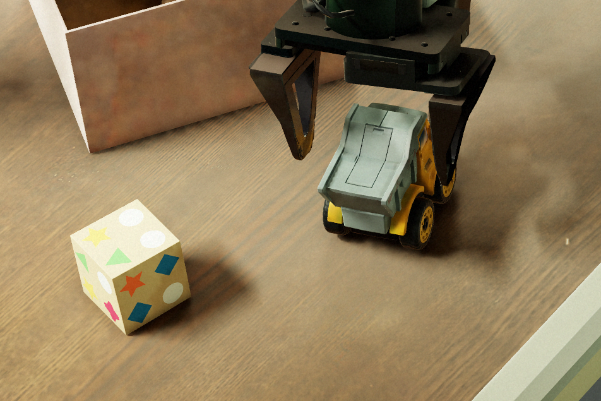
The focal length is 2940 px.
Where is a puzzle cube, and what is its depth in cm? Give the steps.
Location: (112, 247)
Endpoints: (102, 217), (160, 315)
Size in pixels = sqrt((160 - 102)^2 + (315 - 217)^2) = 114 px
Physical size: about 6.9 cm
Depth = focal length * physical size / size in pixels = 2940 * 6.9 / 114 = 177.9 cm
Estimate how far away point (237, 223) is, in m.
1.845
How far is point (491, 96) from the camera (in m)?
1.902
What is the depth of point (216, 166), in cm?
188.7
